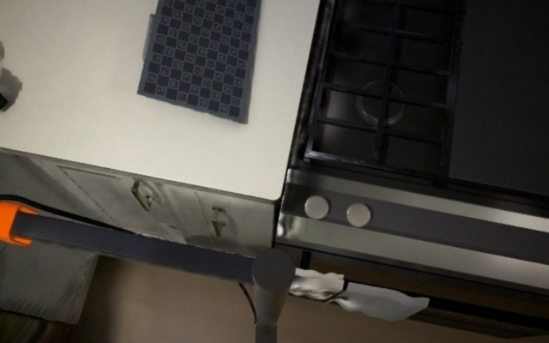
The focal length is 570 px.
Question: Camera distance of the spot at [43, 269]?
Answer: 135.7 centimetres

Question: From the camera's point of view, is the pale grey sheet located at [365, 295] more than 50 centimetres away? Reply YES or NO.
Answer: YES

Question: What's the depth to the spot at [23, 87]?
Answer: 104.0 centimetres

